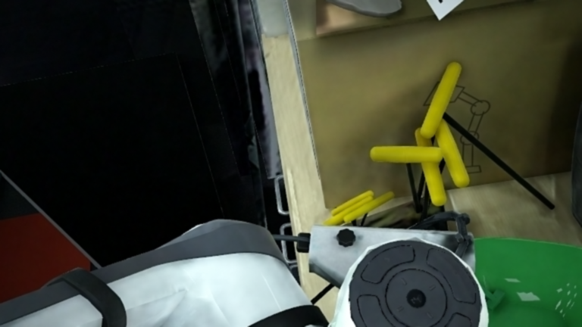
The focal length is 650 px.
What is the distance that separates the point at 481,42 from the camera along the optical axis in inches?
33.28

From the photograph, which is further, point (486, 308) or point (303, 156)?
point (303, 156)

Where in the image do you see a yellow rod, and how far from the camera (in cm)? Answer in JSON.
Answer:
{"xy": [382, 200], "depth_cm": 87.3}

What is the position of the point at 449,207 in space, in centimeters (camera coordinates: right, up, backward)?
(24.6, -6.8, -101.4)

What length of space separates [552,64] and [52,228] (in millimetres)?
1949

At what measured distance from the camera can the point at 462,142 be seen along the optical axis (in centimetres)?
96.7

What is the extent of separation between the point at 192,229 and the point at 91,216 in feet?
6.529

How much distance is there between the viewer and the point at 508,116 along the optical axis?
36.88 inches

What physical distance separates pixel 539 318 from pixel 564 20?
0.386m

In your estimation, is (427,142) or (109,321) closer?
(109,321)

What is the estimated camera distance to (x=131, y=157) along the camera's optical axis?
2.485 metres

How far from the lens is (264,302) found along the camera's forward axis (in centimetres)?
37.7

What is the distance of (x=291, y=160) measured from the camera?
1143 mm

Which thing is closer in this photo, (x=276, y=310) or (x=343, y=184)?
(x=276, y=310)

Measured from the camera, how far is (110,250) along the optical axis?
2.153 m

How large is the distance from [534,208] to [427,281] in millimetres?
713

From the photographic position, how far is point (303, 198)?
1.073 metres

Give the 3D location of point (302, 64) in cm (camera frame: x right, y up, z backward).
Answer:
(1.5, 12.9, -85.1)
